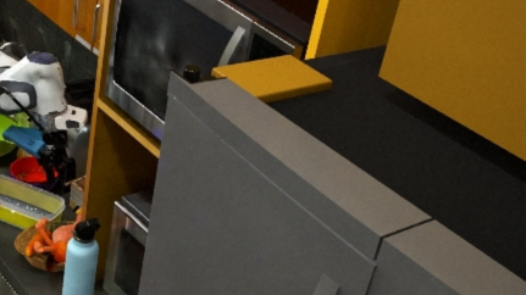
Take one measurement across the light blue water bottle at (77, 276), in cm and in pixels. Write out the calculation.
Physical size ≈ 7.3 cm
Edges: (63, 275), (95, 279)
Size in pixels = √((95 - 63)² + (279 - 275)²) = 32 px
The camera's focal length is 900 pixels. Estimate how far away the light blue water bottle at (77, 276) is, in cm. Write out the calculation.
Depth = focal length × physical size / size in pixels = 900 × 7.3 / 32 = 205.3 cm
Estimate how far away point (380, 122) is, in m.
1.213
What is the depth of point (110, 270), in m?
2.156
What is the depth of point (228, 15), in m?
1.545
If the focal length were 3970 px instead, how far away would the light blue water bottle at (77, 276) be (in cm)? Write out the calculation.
Depth = focal length × physical size / size in pixels = 3970 × 7.3 / 32 = 905.7 cm
